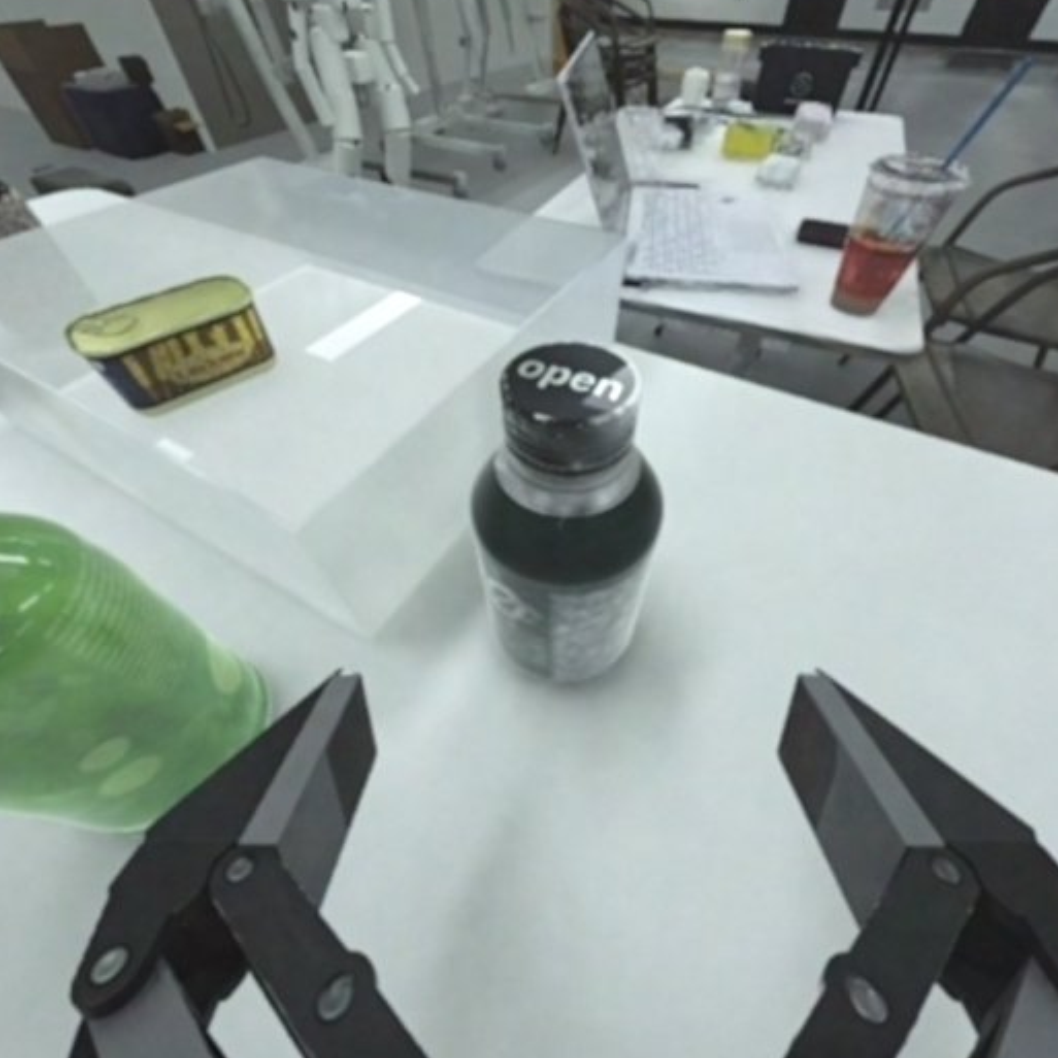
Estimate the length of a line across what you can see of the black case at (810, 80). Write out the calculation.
Real size ~ 21.7 cm
Opposite edges: (757, 76), (847, 83)
Size in the image = sqrt((847 - 757)**2 + (83 - 76)**2) = 90 px
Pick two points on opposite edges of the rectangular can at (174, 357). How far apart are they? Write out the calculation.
Real size ~ 7.7 cm
Opposite edges: (149, 293), (193, 403)
Size in the image = sqrt((193 - 149)**2 + (403 - 293)**2) = 118 px
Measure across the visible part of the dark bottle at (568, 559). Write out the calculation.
Real size ~ 5.6 cm
Opposite edges: (478, 555), (651, 563)
Size in the image = sqrt((651 - 478)**2 + (563 - 555)**2) = 173 px
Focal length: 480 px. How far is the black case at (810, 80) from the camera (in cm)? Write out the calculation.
Distance = focal length * real size / size in the image = 480 * 21.7 / 90 = 115.7 cm
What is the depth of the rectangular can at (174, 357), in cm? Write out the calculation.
Distance = focal length * real size / size in the image = 480 * 7.7 / 118 = 31.3 cm
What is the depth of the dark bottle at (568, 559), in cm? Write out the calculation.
Distance = focal length * real size / size in the image = 480 * 5.6 / 173 = 15.5 cm
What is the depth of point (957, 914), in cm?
6.8
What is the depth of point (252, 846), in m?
0.076
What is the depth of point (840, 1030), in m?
0.058
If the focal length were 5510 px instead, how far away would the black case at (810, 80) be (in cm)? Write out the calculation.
Distance = focal length * real size / size in the image = 5510 * 21.7 / 90 = 1328.5 cm
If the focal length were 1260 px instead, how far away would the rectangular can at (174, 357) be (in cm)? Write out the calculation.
Distance = focal length * real size / size in the image = 1260 * 7.7 / 118 = 82.2 cm
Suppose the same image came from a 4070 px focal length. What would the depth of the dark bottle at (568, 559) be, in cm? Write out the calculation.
Distance = focal length * real size / size in the image = 4070 * 5.6 / 173 = 131.7 cm
